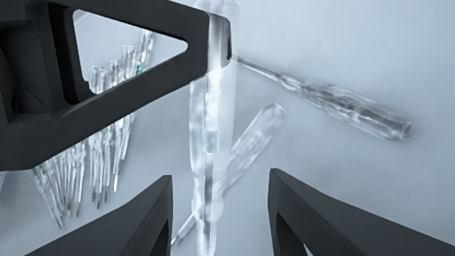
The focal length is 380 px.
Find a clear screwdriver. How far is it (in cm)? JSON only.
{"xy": [248, 138], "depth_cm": 26.4}
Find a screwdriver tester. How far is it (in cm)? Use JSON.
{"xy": [215, 117], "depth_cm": 13.2}
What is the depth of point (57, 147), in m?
0.120
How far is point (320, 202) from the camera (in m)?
0.081
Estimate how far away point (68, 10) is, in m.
0.143
